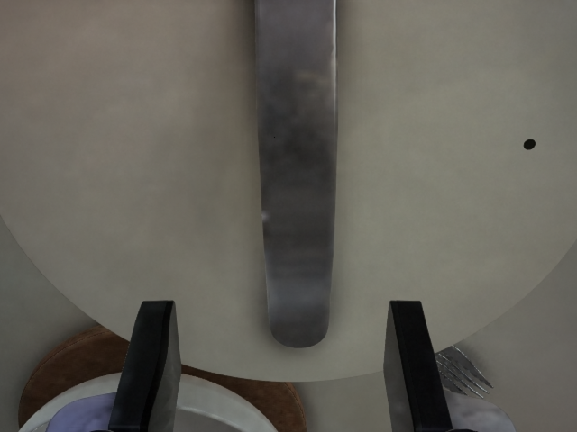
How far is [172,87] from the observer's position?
21.4 cm

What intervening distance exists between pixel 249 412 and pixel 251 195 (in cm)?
20.0

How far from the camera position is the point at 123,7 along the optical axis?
0.660 feet

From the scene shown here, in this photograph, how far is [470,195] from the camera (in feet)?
0.77

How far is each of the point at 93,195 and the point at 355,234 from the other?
0.09 meters

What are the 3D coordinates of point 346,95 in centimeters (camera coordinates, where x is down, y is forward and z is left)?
(-3.6, 21.5, -1.7)

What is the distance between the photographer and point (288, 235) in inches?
8.20

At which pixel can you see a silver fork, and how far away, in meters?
(456, 354), 0.435 meters

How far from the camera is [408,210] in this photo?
237 millimetres

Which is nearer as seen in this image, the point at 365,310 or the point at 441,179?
the point at 441,179

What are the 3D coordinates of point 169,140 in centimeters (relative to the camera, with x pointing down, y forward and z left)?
(-2.3, 22.3, 3.7)

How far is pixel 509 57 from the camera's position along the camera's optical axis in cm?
20.9

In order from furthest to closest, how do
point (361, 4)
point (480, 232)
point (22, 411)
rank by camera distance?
1. point (22, 411)
2. point (480, 232)
3. point (361, 4)

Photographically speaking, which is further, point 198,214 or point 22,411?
point 22,411

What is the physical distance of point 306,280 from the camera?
0.744 ft

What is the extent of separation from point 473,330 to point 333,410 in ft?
0.73

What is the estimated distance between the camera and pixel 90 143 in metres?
0.22

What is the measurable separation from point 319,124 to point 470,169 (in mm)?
62
